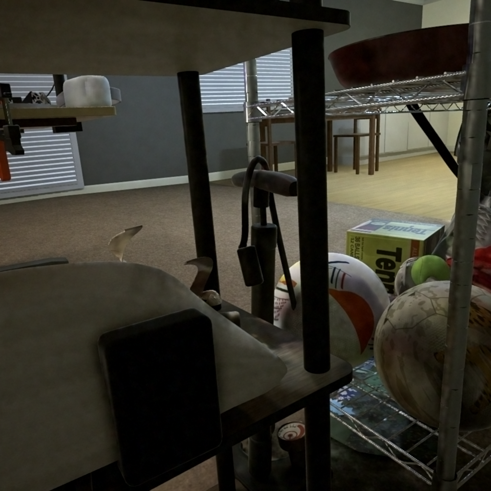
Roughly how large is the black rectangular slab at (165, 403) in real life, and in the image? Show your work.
Real span ≈ 11.8 cm
Endpoints: (152, 318), (176, 466)
Span in pixels = √((176 − 152)² + (466 − 318)²) = 150 px
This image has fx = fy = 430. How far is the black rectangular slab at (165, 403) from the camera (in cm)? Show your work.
Depth = focal length × real span / span in pixels = 430 × 11.8 / 150 = 33.8 cm
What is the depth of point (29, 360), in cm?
29.6
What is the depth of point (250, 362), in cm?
37.9
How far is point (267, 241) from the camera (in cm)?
64.0
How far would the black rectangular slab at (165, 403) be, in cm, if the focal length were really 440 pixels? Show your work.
Depth = focal length × real span / span in pixels = 440 × 11.8 / 150 = 34.6 cm
